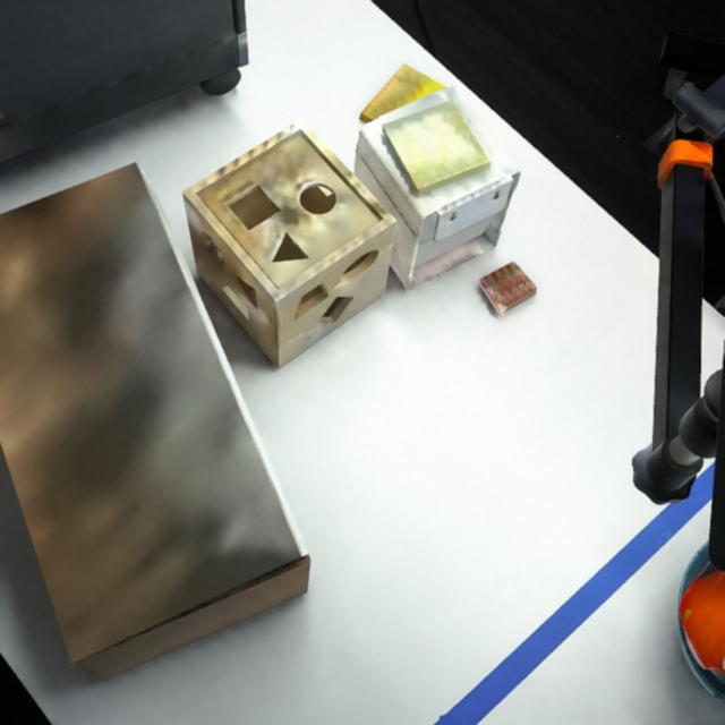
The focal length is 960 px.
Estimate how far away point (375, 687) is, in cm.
84.7
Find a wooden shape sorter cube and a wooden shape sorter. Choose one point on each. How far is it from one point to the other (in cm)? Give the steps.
Wooden shape sorter cube: at (351, 283), depth: about 92.6 cm
Wooden shape sorter: at (293, 162), depth: about 90.8 cm
Gap in the image plane: about 12.5 cm
Depth gap = 92.6 - 90.8 = 1.8 cm
Distance = sqrt(gap in the image plane^2 + depth gap^2) = sqrt(12.5^2 + 1.8^2) = 12.6 cm
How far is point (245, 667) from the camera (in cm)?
84.7
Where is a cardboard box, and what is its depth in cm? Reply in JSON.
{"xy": [186, 543], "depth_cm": 75.0}
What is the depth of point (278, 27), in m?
1.155
